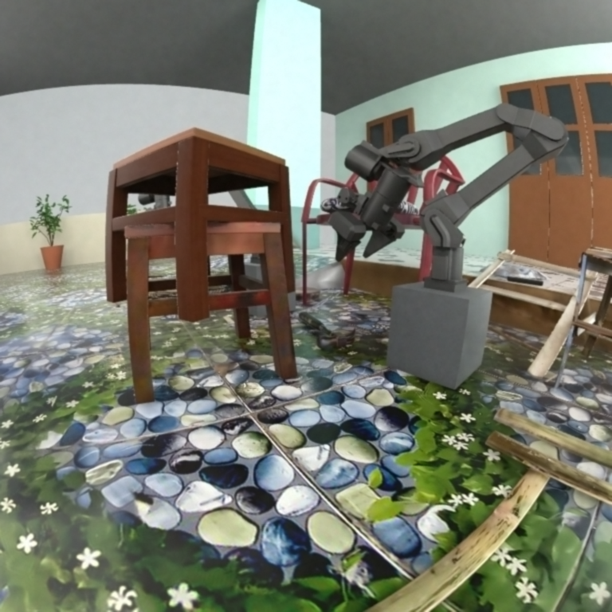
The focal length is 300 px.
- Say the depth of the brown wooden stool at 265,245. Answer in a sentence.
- Along the camera's viewing axis, the brown wooden stool at 265,245 is 0.439 m out.
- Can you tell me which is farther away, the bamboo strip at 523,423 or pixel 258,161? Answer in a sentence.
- Ranking the bamboo strip at 523,423 and pixel 258,161 by depth, the farther comes out as pixel 258,161.
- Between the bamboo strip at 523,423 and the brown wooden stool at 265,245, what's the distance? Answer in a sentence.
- The distance of the bamboo strip at 523,423 from the brown wooden stool at 265,245 is about 0.444 m.
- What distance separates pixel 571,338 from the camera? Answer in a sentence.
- The distance between the lens and pixel 571,338 is 0.365 m.
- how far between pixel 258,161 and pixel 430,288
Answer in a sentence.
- The direct distance between pixel 258,161 and pixel 430,288 works out to 0.353 m.
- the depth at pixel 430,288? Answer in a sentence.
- Pixel 430,288 appears at a camera distance of 0.487 m.
